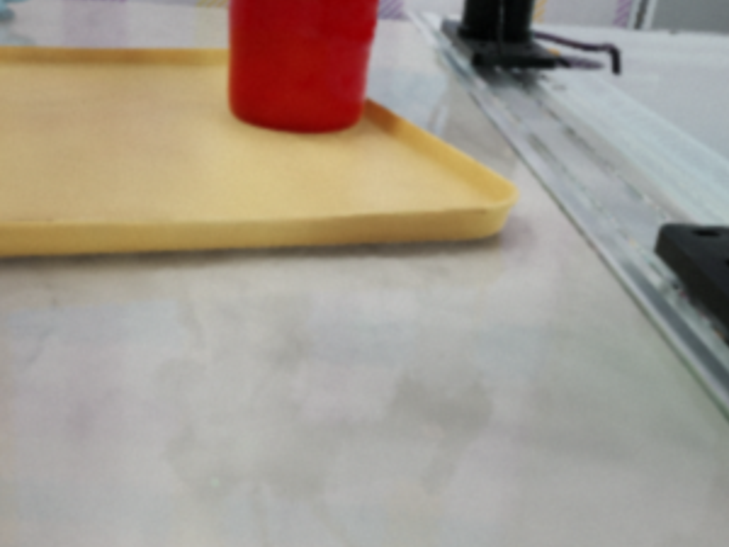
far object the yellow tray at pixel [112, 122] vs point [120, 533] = the yellow tray at pixel [112, 122]
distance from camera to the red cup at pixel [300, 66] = 0.504 meters
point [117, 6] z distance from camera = 1.008 meters
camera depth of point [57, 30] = 0.821 meters
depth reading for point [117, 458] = 0.226 meters
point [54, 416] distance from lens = 0.239 meters
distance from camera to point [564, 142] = 0.595 meters
